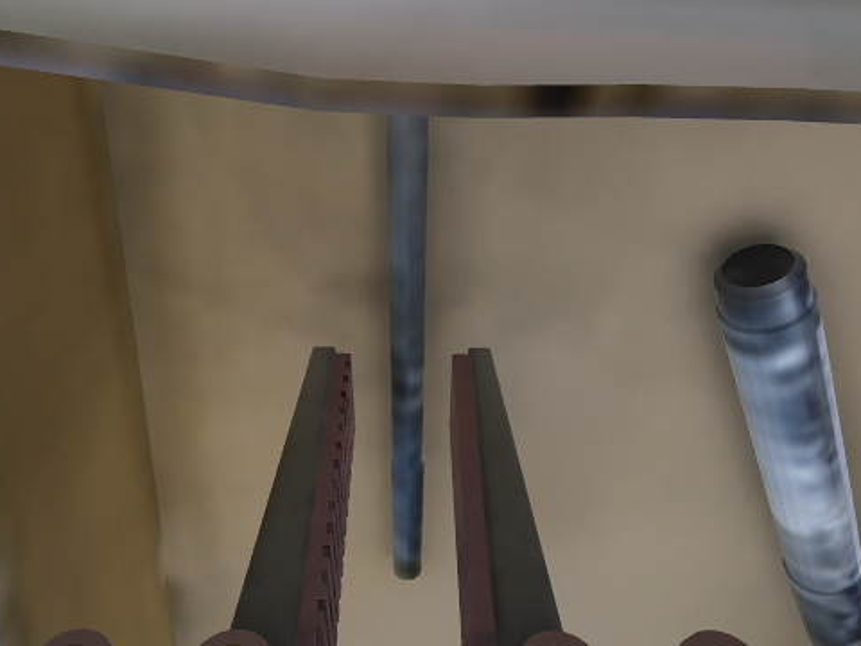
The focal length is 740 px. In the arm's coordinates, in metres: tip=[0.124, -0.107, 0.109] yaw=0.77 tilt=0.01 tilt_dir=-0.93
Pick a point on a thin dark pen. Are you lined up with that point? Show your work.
Thin dark pen: pixel (408, 533)
Where the gripper would land: (403, 339)
Error right in the image ~ 0.001 m
Error up in the image ~ -0.065 m
Image right, in the arm's axes = (cos(yaw), sin(yaw)) = (cos(0.77), sin(0.77)) = (0.718, 0.696)
Image up, in the arm's axes = (-sin(yaw), cos(yaw)) = (-0.696, 0.718)
Move = error right * image right + error up * image up = 0.001 * (0.718, 0.696) + (-0.065) * (-0.696, 0.718) = (0.046, -0.046) m
New position = tip + move = (0.124, -0.107) + (0.046, -0.046) = (0.170, -0.153) m
Length of the move = sqrt(0.046**2 + (-0.046)**2) = 0.065 m
Lined up (within 0.02 m)? 0.065 >= 0.02, so no
